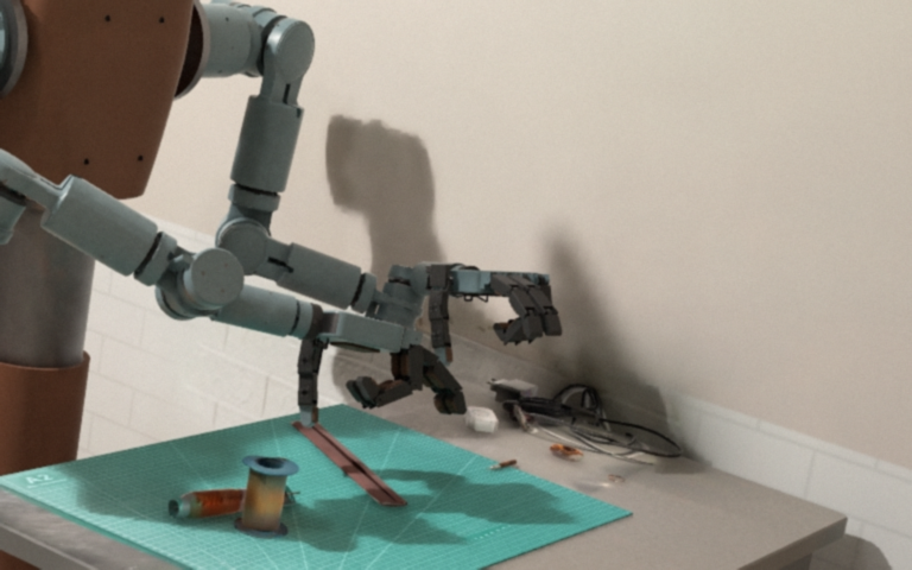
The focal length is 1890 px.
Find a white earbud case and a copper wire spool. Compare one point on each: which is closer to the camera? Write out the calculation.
White earbud case: at (475, 415), depth ≈ 249.8 cm
Copper wire spool: at (259, 515), depth ≈ 199.1 cm
Compare the depths: 199.1 < 249.8
Closer to the camera: copper wire spool
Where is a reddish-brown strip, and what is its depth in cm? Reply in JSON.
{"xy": [379, 487], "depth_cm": 219.1}
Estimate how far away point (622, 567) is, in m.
2.097
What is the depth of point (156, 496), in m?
2.050
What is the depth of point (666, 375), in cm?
259.8
